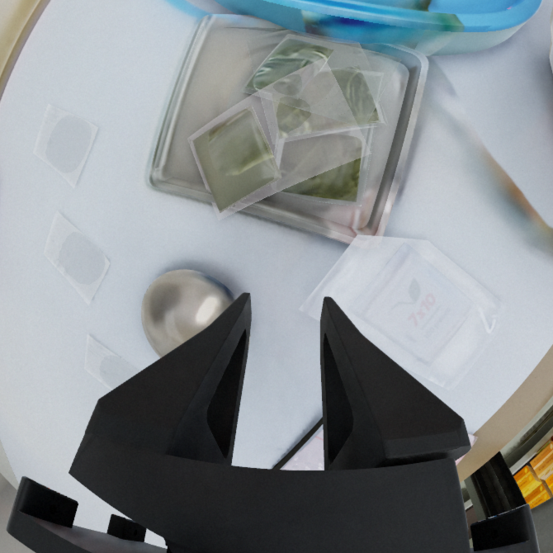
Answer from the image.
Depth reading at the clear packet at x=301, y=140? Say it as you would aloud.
one hundred forty-eight millimetres
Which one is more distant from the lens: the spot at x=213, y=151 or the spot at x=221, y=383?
the spot at x=213, y=151
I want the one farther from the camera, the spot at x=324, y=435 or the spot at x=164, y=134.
the spot at x=164, y=134
